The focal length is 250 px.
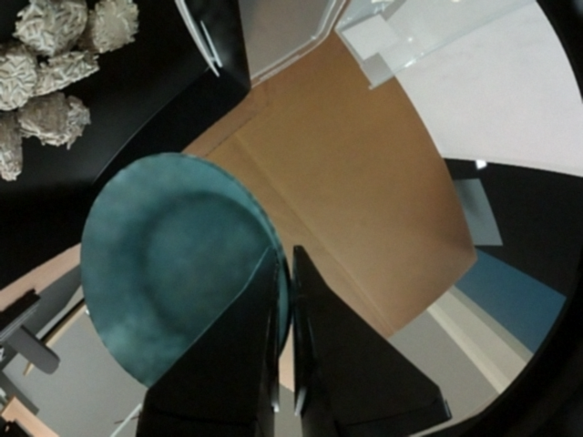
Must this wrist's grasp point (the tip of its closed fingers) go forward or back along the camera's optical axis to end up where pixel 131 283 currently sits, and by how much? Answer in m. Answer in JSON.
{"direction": "forward", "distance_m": 0.033}

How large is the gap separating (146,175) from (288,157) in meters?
0.46

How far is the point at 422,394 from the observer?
1.14 inches

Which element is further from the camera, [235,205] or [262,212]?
[235,205]

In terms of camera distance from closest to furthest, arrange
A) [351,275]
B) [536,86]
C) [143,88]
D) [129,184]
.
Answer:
1. [129,184]
2. [143,88]
3. [536,86]
4. [351,275]

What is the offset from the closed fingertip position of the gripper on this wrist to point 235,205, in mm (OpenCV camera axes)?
(-27, -25, 35)

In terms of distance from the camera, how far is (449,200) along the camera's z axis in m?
0.62

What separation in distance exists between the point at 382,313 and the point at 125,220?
73.8cm

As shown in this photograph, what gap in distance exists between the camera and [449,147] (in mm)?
521

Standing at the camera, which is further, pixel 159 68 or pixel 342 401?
pixel 159 68

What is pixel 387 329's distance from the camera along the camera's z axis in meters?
0.71

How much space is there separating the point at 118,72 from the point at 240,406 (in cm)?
15.5

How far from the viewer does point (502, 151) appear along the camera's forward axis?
0.35 metres

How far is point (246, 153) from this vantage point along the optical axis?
1.765ft

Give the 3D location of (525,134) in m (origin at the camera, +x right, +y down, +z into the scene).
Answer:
(0.389, -0.140, 0.273)

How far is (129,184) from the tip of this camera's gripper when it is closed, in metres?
0.09

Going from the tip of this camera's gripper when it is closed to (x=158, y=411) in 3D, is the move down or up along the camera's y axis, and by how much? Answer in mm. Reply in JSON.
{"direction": "down", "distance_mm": 19}

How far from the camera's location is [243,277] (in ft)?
0.45

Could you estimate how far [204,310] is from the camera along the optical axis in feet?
0.46

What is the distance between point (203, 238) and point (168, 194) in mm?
33

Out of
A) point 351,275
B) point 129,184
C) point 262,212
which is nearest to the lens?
point 262,212

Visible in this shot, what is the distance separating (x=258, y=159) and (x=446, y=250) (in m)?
0.61

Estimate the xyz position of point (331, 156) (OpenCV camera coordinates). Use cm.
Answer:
(9.1, -14.3, 55.8)

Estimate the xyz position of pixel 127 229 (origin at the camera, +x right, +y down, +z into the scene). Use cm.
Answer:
(-9.9, 0.7, 13.0)

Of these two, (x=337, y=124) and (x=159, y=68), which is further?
(x=337, y=124)

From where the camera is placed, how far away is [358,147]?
1.834 ft

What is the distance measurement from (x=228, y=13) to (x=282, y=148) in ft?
1.57
